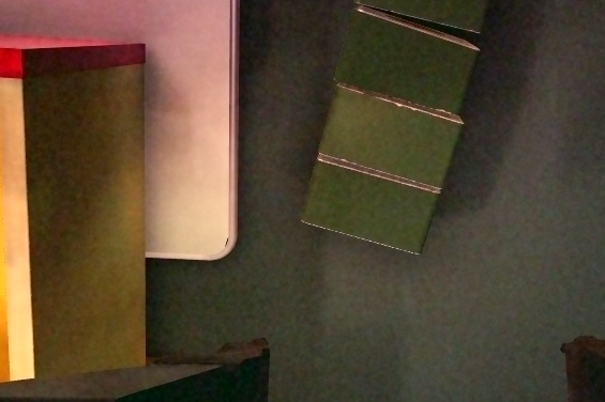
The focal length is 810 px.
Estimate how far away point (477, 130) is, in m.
0.268
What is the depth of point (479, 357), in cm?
29.1
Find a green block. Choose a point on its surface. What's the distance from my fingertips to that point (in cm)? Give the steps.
Where the fingertips would meet: at (415, 359), depth: about 15.9 cm
Green block: at (386, 71), depth: about 22.6 cm
Forward = object depth - fingertip depth = 22.6 - 15.9 = 6.7 cm
Right of the fingertips: about -0.6 cm
Down from the fingertips: about -7.0 cm
Straight-line distance = sqrt(forward^2 + right^2 + down^2) = sqrt(6.7^2 + (-0.6)^2 + (-7.0)^2) = 9.7 cm
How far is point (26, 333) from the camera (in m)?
0.182
